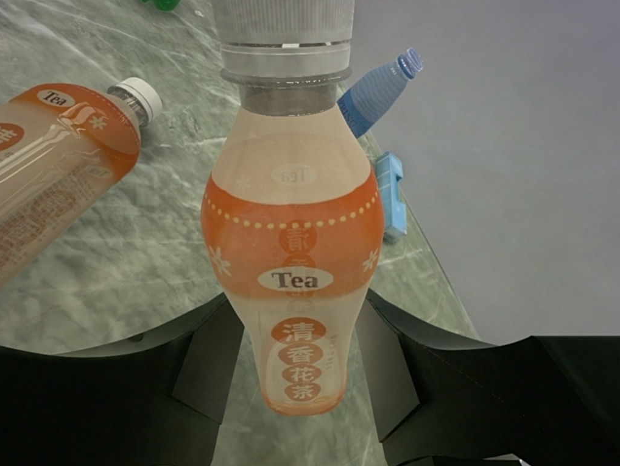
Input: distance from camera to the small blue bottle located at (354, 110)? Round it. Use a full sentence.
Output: The distance between the lens and the small blue bottle located at (354, 110) is 35 cm.
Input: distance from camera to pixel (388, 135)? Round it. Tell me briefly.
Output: Along the camera's viewing axis, pixel (388, 135) is 53 cm out.
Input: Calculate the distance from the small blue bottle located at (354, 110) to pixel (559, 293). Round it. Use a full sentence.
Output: A string stretched from the small blue bottle located at (354, 110) to pixel (559, 293) would measure 46 cm.
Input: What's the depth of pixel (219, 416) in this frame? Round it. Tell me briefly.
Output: The range from the camera to pixel (219, 416) is 10 cm.
